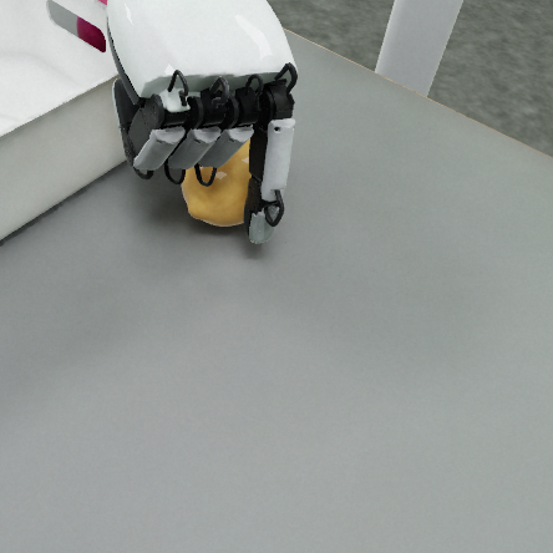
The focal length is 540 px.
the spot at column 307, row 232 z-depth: 16.1 inches
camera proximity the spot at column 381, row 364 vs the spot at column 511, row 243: the spot at column 381, row 364
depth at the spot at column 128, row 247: 15.1 inches
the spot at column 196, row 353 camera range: 13.5 inches
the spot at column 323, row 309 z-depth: 14.6 inches
